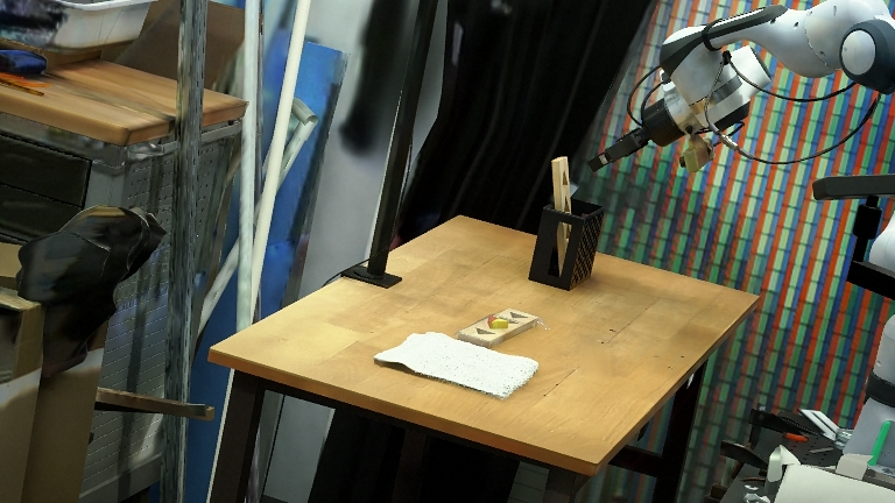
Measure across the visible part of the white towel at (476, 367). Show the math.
Physical span: about 20.5 cm
Endpoints: (399, 345), (526, 382)
Apparent span = sqrt((526 - 399)^2 + (382 - 345)^2) = 132 px
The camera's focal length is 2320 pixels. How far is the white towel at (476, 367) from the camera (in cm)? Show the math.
Depth = focal length * physical span / apparent span = 2320 * 20.5 / 132 = 360.3 cm
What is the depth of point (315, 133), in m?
4.921
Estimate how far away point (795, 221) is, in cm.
451.4
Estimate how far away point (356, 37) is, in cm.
499.2
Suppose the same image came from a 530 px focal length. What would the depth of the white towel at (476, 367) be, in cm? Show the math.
Depth = focal length * physical span / apparent span = 530 * 20.5 / 132 = 82.3 cm
